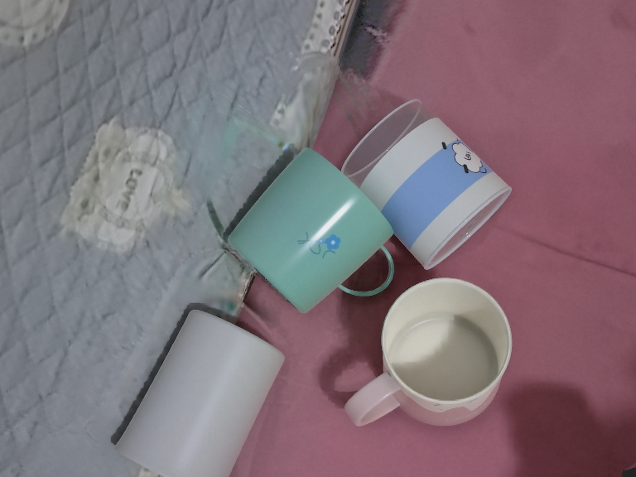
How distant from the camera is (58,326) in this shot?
0.66 meters

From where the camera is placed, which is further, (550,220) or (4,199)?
(550,220)

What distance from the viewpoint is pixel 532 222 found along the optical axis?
2.447 ft

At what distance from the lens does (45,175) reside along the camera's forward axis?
0.62 meters

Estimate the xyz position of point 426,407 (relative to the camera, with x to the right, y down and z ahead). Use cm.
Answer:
(7.0, 11.0, 64.1)

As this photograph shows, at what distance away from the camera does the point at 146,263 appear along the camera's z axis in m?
0.70

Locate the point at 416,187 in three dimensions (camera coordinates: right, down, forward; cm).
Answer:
(6.8, -3.5, 68.3)

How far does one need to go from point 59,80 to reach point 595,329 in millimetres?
411

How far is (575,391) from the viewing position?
700 mm

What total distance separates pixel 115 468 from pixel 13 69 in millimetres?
286

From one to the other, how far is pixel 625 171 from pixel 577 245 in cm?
6.4

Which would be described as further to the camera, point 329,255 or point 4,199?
point 329,255

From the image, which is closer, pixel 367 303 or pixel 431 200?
pixel 431 200

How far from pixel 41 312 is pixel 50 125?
0.414ft

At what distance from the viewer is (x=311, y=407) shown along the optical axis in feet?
2.33

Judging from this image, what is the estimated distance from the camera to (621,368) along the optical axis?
707mm

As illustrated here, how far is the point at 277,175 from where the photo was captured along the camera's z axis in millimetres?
741
